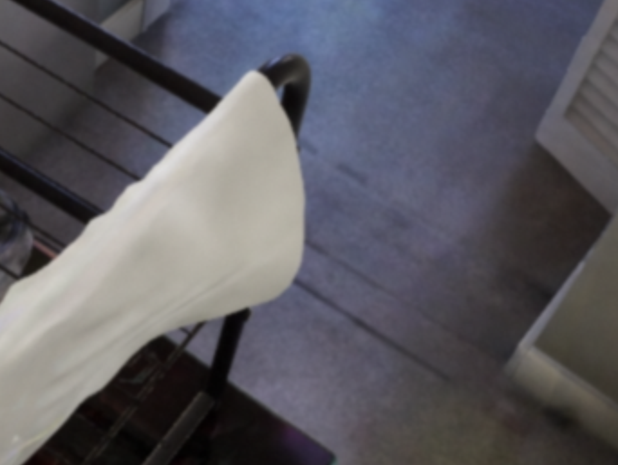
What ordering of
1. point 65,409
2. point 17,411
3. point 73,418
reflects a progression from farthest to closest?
point 73,418 → point 65,409 → point 17,411

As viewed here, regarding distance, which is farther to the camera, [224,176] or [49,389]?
[224,176]

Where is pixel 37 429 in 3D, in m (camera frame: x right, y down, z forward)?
(-0.111, 0.081, 0.514)

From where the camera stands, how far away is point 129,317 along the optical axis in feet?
1.739

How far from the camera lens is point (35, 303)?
0.511m

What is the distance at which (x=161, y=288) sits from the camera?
542 mm

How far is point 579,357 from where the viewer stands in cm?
186.6

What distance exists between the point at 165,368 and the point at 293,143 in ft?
0.826

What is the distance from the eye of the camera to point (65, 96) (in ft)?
6.661

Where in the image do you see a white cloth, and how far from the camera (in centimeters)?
(205, 252), 56.3 centimeters

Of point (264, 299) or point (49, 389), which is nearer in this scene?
point (49, 389)

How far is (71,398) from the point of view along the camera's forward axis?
52.4 cm

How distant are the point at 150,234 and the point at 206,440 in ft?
1.413

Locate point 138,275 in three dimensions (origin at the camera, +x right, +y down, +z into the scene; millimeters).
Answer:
(-72, 18, 532)

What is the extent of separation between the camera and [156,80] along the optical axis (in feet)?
2.367

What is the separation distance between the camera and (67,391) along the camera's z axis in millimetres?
516

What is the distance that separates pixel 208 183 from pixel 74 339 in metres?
0.100

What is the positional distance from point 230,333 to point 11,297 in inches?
13.22
